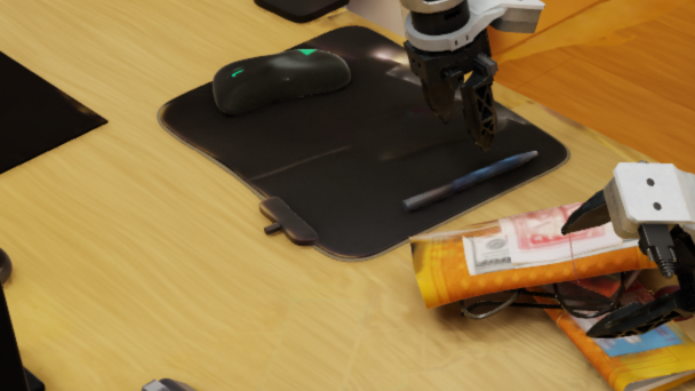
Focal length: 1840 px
Input: Can you estimate how far the blue pen at (511, 161) is from pixel (546, 97) (m)? Leave out the unit.
Output: 1.62
Input: Next, the distance between pixel (514, 24) and pixel (557, 138). In m, please. Leave out the unit.
Output: 0.17
Input: How far from the camera would you say the blue pen at (511, 161) is (m)? Leave out the unit.
Output: 1.64
